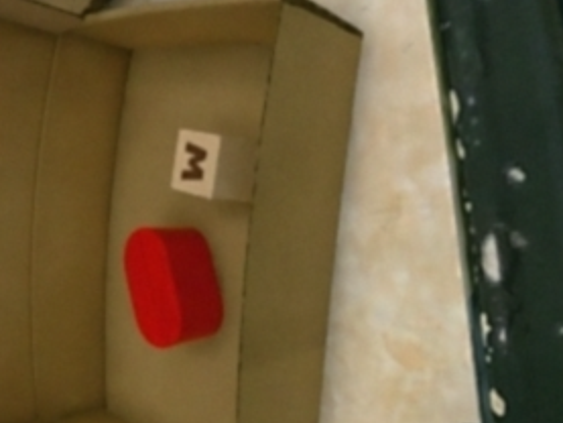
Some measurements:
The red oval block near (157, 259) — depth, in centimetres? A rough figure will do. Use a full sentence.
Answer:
The red oval block near (157, 259) has a depth from the camera of 27 centimetres.
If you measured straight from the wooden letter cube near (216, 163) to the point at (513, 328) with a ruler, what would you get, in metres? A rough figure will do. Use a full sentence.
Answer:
A string stretched from the wooden letter cube near (216, 163) to the point at (513, 328) would measure 0.15 metres.
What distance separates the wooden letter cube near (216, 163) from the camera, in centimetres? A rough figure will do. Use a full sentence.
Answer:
The wooden letter cube near (216, 163) appears at a camera distance of 25 centimetres.
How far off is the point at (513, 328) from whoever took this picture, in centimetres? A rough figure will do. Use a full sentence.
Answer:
The point at (513, 328) appears at a camera distance of 19 centimetres.
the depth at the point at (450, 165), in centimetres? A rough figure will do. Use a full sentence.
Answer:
From the viewpoint of this photo, the point at (450, 165) is 21 centimetres away.
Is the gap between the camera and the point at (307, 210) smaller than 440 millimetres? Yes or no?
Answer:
Yes.
